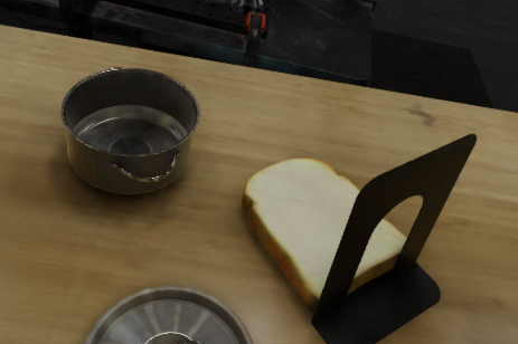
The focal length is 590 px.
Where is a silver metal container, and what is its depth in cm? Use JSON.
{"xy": [135, 150], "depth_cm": 56.3}
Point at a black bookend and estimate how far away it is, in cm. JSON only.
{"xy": [347, 322], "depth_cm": 45.6}
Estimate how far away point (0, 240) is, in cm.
46.5
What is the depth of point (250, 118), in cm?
62.7
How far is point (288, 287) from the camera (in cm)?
47.3
